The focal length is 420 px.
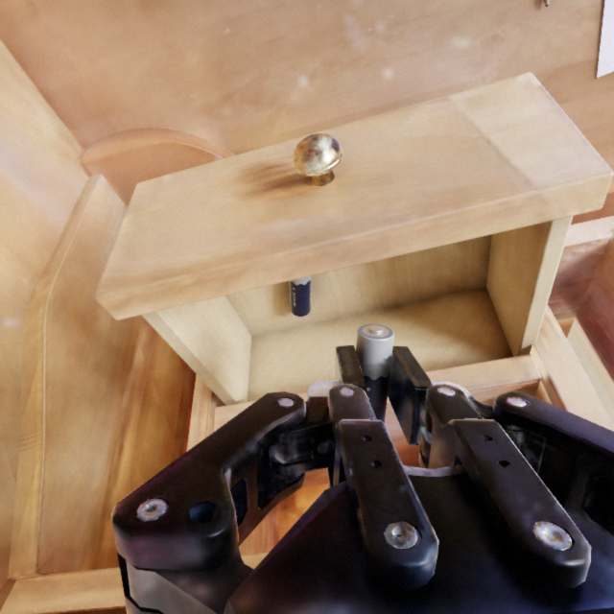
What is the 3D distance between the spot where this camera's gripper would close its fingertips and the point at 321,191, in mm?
78

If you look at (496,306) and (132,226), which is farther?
(496,306)

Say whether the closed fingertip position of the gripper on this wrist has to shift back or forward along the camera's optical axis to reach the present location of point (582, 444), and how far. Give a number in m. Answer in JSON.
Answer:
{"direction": "back", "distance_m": 0.068}

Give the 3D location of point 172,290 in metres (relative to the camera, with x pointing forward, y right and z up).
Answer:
(0.177, -0.056, 0.007)

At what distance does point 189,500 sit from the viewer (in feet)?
0.273

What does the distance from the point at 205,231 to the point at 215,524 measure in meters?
0.133

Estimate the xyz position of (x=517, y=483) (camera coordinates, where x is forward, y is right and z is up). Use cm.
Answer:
(8.4, 4.2, -3.5)

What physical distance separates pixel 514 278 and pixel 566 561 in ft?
0.624

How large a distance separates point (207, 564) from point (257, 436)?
0.032 metres

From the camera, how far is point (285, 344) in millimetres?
314

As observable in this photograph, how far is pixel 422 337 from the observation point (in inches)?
11.35

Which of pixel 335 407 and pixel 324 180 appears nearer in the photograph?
pixel 335 407

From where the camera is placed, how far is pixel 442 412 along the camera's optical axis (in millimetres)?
117

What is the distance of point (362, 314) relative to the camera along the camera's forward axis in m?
0.313

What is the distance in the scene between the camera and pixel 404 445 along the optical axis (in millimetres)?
301

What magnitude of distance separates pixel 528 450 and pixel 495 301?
0.565 ft

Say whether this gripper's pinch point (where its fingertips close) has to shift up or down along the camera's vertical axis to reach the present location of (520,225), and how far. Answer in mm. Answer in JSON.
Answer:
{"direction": "up", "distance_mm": 57}

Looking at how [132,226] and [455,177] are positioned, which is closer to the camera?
[455,177]

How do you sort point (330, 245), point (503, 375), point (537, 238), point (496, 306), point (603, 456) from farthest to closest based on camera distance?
point (496, 306)
point (503, 375)
point (537, 238)
point (330, 245)
point (603, 456)

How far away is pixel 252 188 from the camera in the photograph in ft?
0.646

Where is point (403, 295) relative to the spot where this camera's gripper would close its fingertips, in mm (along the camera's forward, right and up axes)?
(128, 43, 34)

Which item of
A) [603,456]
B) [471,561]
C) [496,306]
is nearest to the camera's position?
[471,561]

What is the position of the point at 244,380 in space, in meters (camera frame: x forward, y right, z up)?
(0.295, -0.044, -0.051)

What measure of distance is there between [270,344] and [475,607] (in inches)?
10.18

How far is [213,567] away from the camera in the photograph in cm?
7.8

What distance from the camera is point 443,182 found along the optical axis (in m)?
0.166

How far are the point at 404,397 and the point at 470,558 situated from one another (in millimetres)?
73
